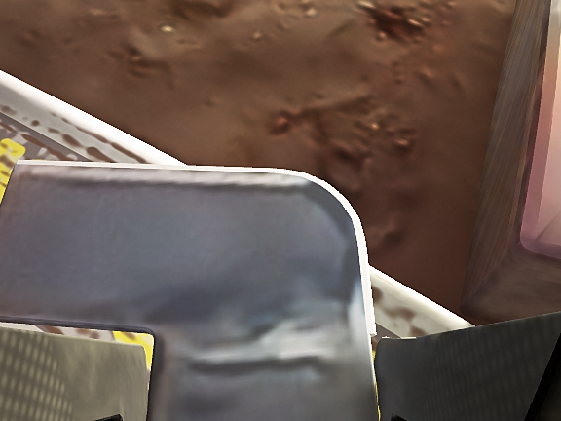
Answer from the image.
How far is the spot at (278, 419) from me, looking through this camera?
The spot at (278, 419) sits about 9.0 centimeters away.
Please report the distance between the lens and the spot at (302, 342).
Approximately 9.5 centimeters.
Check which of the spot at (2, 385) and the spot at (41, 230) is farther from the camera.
That's the spot at (41, 230).
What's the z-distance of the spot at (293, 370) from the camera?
Roughly 9.3 centimeters.
